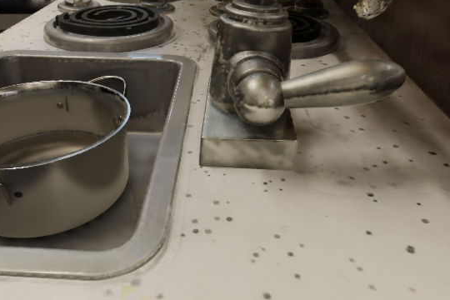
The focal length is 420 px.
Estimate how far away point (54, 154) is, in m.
0.35
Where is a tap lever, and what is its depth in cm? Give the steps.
Position in the image: (249, 87)
Edges: (230, 92), (394, 92)
Size in the image = 394 - 230 = 164 px
True size: about 7.6 cm
Distance from the camera = focal length * true size / size in the image = 420 * 7.6 / 164 = 19.5 cm
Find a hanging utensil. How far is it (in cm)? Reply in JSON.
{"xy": [374, 2], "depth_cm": 27.0}
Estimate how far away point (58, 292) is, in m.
0.15
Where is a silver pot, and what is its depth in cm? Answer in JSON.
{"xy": [23, 132], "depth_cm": 34.5}
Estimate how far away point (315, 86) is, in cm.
19.1
